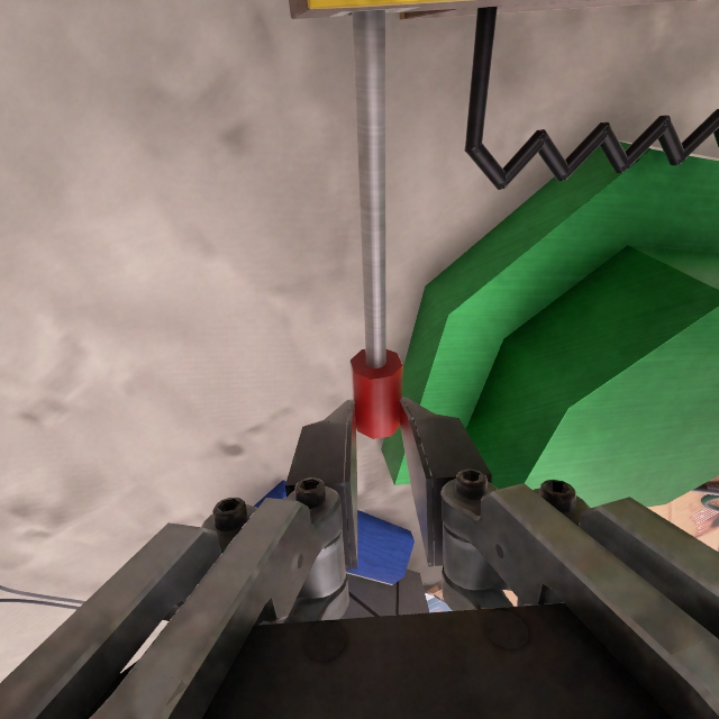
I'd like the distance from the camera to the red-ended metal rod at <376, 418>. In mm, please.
127 mm
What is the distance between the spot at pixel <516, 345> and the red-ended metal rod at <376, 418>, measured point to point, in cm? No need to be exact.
6 cm
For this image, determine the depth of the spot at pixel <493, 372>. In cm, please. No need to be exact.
17 cm
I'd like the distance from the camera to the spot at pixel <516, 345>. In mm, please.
153 mm
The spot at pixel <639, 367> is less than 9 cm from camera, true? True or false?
false
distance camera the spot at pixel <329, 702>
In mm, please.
39 mm
